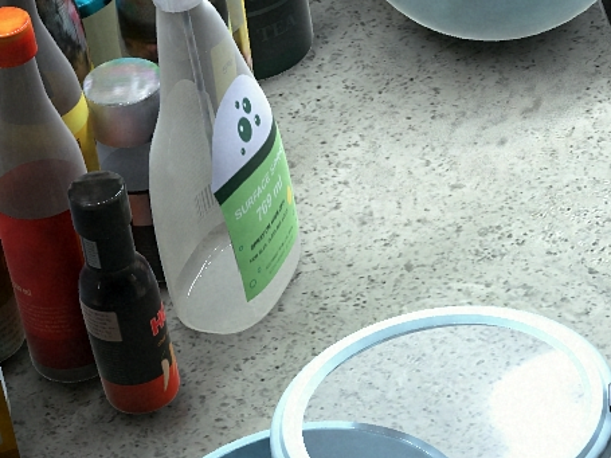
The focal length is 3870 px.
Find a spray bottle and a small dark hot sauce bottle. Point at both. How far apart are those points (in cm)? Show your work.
Spray bottle: at (208, 93), depth ≈ 225.3 cm
Small dark hot sauce bottle: at (113, 320), depth ≈ 223.6 cm
Gap across the image ≈ 14.3 cm
Depth gap = 225.3 - 223.6 = 1.7 cm
Total distance = √(gap across the image² + depth gap²) = √(14.3² + 1.7²) = 14.4 cm
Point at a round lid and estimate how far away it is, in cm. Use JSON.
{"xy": [379, 395], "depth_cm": 208.3}
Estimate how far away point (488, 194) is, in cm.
242.0
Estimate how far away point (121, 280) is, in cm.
222.7
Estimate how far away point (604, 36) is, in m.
2.539
